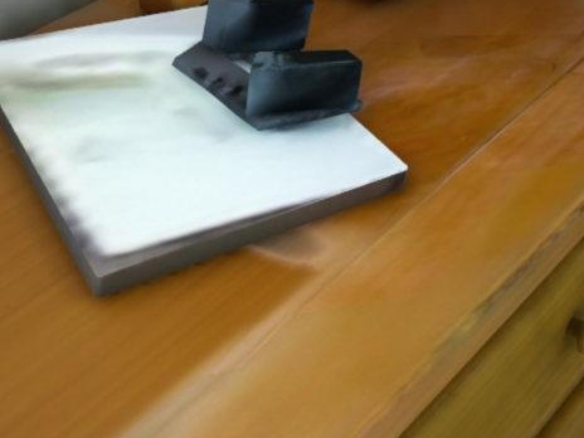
What's the straight distance from the surface at (220, 215) over to the white board seen at (193, 181)? Give it in cm. Reply in plain English.
About 4.4 centimeters, straight-line.
For the surface at (77, 106) and the surface at (106, 302), how much farther from the camera is the first? Give it in cm. Reply in plain English.
That's about 16.0 centimeters.
Give me the depth of the surface at (524, 346). Give it in cm. Reply in plain English.
I'd say 83.3 centimeters.
